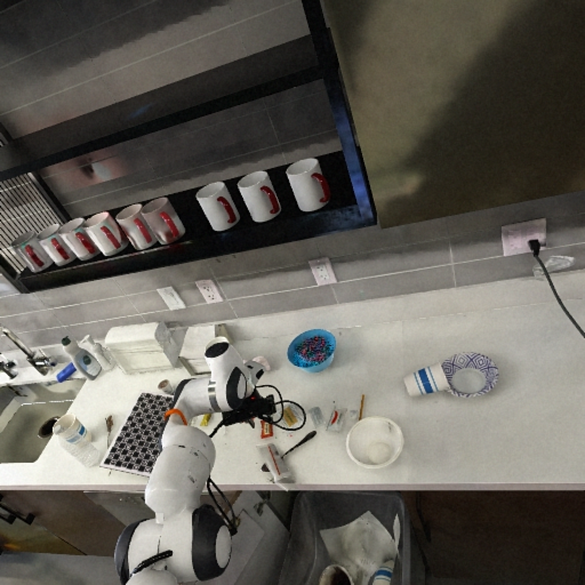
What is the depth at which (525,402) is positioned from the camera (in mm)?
1202

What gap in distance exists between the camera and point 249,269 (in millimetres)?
1545

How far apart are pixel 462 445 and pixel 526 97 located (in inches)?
33.25

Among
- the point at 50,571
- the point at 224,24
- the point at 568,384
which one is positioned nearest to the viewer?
the point at 224,24

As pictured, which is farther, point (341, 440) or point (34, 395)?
point (34, 395)

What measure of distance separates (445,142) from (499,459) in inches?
31.12

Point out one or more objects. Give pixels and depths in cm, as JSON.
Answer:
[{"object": "mug", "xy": [302, 182], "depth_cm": 95.9}, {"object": "patterned paper bowl", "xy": [458, 374], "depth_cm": 133.4}, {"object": "white bowl", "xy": [387, 440], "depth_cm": 124.2}]

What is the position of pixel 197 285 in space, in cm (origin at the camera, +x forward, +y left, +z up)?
(162.8, 34.9, 2.7)

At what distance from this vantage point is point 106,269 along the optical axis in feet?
3.928

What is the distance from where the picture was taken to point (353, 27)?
723 mm

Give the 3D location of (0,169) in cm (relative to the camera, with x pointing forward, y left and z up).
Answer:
(105.3, 69.1, 29.1)

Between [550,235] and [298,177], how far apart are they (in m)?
0.805

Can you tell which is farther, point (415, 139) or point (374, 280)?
point (374, 280)

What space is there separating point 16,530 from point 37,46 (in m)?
2.050

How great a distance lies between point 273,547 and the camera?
1.504 metres

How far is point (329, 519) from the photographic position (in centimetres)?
162.8

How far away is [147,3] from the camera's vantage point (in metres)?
1.044

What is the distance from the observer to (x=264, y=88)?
0.820m
